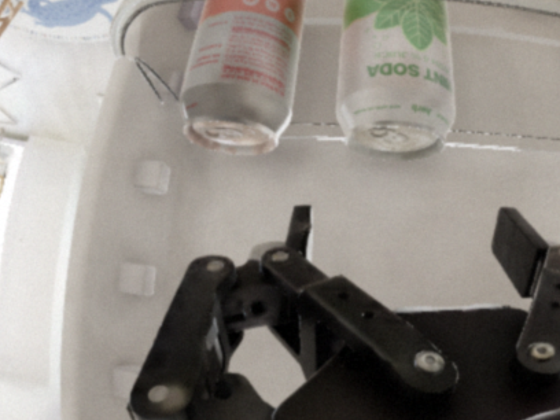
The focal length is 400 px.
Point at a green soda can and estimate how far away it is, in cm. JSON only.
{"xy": [417, 113], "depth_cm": 18.6}
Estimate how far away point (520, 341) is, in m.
0.076
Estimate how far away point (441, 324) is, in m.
0.090
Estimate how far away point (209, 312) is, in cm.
8.8
